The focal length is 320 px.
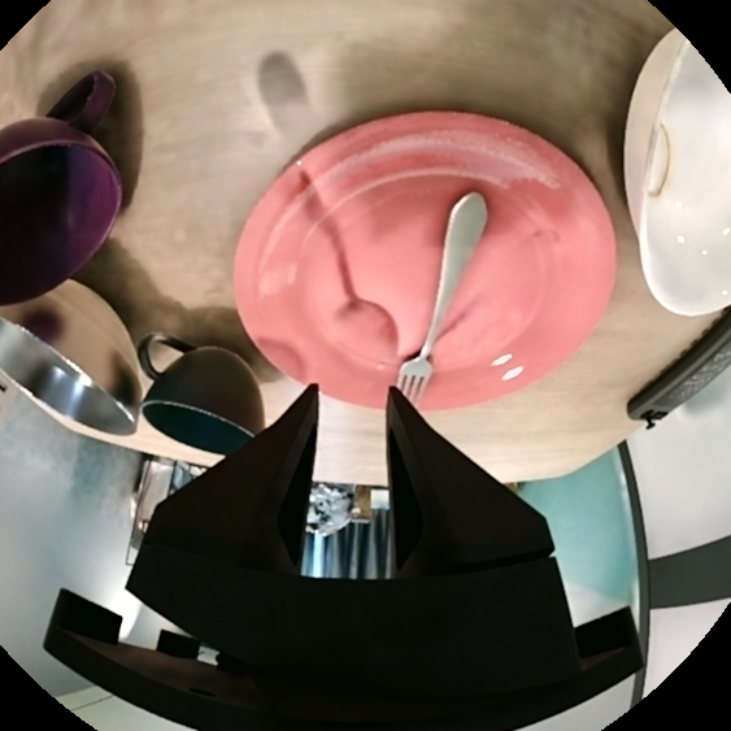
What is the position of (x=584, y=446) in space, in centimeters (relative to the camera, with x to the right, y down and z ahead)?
(35.8, 13.5, 41.9)

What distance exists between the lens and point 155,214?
134 millimetres

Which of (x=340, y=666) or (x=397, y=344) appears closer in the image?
(x=340, y=666)

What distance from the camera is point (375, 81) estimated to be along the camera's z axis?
8.8 cm

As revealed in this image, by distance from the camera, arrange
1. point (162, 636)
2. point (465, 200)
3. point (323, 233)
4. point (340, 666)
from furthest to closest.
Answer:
point (323, 233), point (465, 200), point (162, 636), point (340, 666)

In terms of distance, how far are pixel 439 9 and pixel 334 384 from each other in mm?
236

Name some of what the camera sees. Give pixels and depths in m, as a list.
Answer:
- bowl (56, 360): 0.207 m
- purple cup (47, 221): 0.103 m
- handheld controller (684, 382): 0.216 m
- silver fork (471, 208): 0.127 m
- dark teal cup (216, 404): 0.179 m

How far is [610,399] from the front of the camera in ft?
0.96

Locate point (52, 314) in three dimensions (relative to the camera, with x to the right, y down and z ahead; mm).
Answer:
(-183, -27, 118)

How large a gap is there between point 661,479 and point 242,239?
1.56 m

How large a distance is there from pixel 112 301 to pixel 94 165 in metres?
0.12

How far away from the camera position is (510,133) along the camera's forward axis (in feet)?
0.28

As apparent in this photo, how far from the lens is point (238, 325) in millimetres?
211

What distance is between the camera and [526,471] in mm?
517

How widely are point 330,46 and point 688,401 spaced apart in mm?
1462

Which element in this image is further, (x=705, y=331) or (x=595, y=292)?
(x=705, y=331)

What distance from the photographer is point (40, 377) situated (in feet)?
0.63

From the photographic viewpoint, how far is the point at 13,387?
35.24 inches
